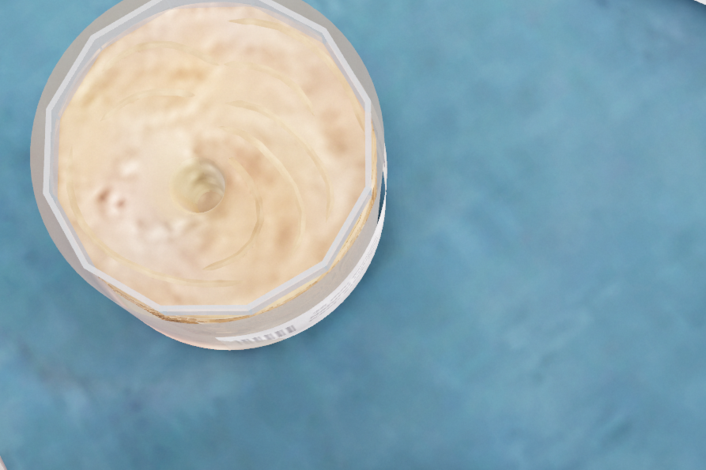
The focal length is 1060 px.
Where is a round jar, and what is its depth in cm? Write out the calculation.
Pixel: (82, 62)
Edges: (64, 52), (370, 262)
Size in the image = sqrt((370 - 64)^2 + (262 - 52)^2) = 371 px
Actual size ≈ 9.2 cm
Depth = focal length * actual size / size in the image = 1060 * 9.2 / 371 = 26.3 cm
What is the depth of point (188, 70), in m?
0.26
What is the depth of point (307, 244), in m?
0.25
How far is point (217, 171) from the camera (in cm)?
26.2
